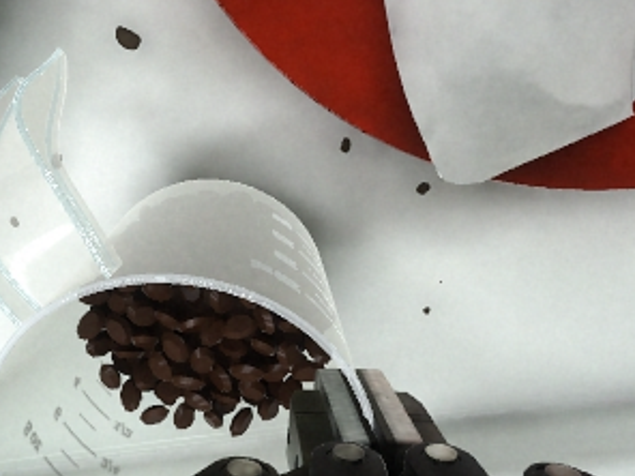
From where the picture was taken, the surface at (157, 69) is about 8 inches away.
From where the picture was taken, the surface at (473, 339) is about 10 inches away.
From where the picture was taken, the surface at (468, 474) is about 5 inches away.
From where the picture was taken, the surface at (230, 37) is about 8 inches away.
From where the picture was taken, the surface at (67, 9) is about 8 inches away.
